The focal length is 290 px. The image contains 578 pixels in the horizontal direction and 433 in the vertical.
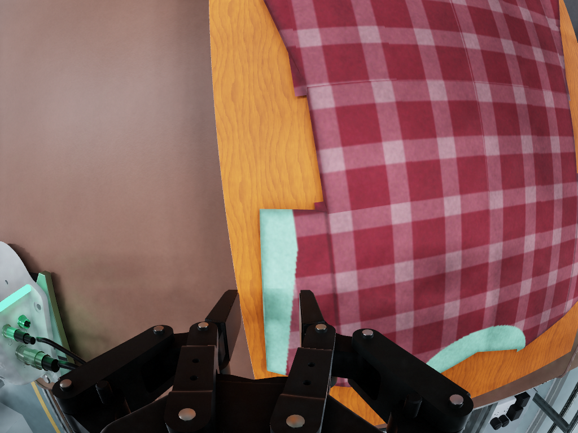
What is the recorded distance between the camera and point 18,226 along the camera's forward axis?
11.06 inches

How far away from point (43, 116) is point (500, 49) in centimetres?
48.3

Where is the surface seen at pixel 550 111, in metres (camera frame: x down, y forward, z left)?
(-0.089, 0.168, -0.221)

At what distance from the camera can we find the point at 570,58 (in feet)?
0.536

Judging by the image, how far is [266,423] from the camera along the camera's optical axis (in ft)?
0.215

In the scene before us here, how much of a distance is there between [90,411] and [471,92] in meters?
0.266

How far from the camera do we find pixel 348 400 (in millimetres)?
207

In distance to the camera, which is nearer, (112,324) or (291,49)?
(291,49)

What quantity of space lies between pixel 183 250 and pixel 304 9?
24.2cm

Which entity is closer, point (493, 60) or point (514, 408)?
point (493, 60)

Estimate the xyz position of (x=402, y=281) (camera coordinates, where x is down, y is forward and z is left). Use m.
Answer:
(0.044, 0.186, -0.077)

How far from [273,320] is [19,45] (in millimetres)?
496

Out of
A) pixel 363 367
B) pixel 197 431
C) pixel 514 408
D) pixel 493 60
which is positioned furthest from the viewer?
pixel 514 408

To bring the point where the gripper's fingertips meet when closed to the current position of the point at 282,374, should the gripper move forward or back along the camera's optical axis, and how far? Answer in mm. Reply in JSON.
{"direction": "forward", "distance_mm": 41}

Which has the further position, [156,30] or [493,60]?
[156,30]

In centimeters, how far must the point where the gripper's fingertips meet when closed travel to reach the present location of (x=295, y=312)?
3.4

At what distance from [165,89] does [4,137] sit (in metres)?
0.273

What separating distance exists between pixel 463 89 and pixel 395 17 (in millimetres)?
68

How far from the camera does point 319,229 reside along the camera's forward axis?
0.181 meters

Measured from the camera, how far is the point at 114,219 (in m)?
0.280

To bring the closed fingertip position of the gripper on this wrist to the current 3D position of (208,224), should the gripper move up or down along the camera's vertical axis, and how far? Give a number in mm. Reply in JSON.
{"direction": "up", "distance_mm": 44}

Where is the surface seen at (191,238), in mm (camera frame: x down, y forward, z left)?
(22, 284, 98)

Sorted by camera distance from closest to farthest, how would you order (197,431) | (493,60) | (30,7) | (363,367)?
(197,431) → (363,367) → (493,60) → (30,7)

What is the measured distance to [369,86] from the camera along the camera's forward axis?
168 mm

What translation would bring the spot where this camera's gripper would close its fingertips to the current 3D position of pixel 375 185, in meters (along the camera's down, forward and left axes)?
(-0.071, 0.016, -0.065)

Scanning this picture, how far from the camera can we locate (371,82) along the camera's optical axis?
0.168 m

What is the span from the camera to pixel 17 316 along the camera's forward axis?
23.6 cm
